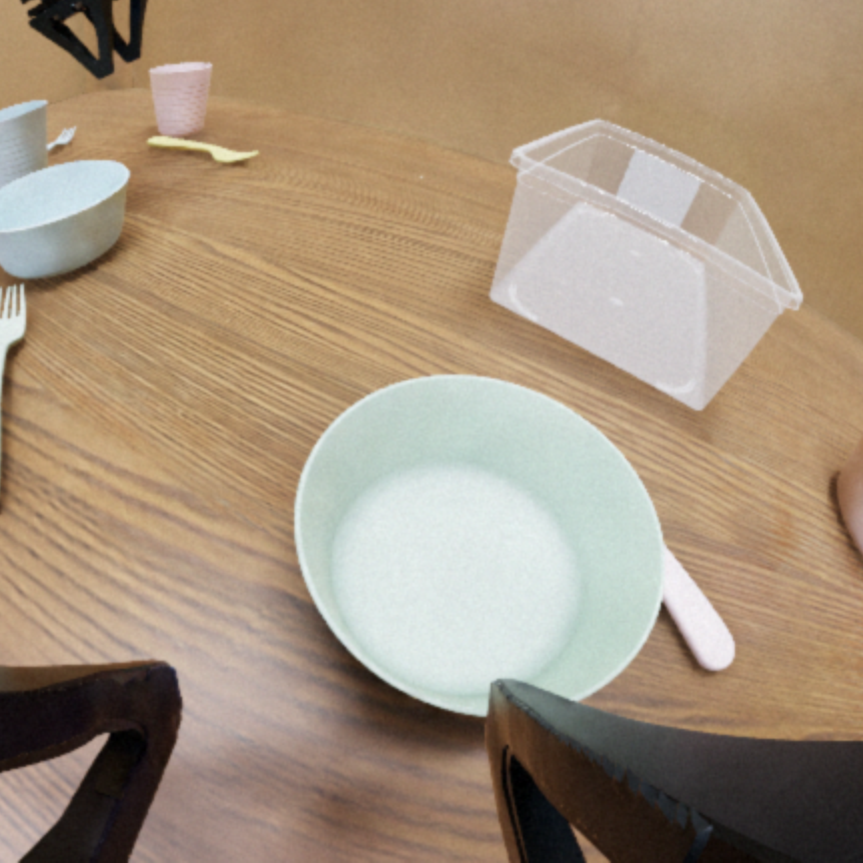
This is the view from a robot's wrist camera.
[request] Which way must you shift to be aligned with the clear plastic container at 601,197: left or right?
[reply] right
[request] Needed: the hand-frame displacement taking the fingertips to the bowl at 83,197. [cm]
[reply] left: 23.9, up: 22.2, forward: 21.9
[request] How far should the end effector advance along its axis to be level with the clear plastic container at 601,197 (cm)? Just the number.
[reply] 13.2
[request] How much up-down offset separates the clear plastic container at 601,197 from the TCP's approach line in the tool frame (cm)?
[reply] up: 16.0
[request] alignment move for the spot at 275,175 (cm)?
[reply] left: 10.4, up: 27.7
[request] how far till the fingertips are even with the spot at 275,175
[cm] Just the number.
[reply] 32.2
